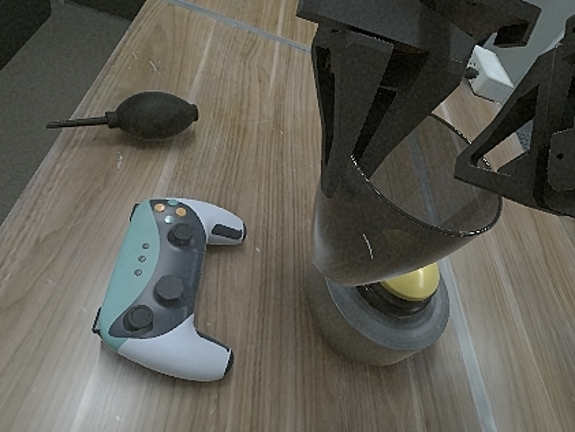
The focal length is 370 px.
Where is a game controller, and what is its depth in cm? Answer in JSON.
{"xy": [137, 294], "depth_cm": 27.4}
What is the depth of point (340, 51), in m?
0.141
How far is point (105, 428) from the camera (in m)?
0.259
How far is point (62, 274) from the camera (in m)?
0.308
